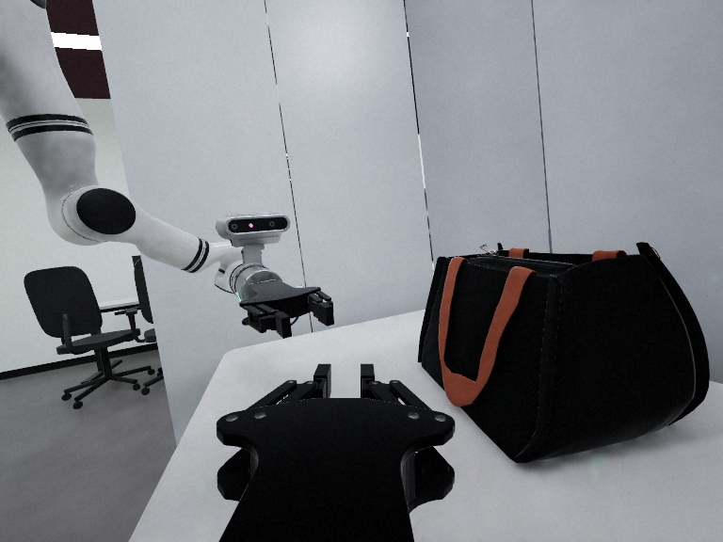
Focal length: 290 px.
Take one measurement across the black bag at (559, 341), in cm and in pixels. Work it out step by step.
Real span ~ 23.1 cm
Edges: (542, 253), (581, 451)
Span in the image = sqrt((581 - 542)**2 + (451 - 253)**2) = 202 px
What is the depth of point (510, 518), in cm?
20.4
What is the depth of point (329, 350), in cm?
61.0
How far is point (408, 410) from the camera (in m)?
0.116
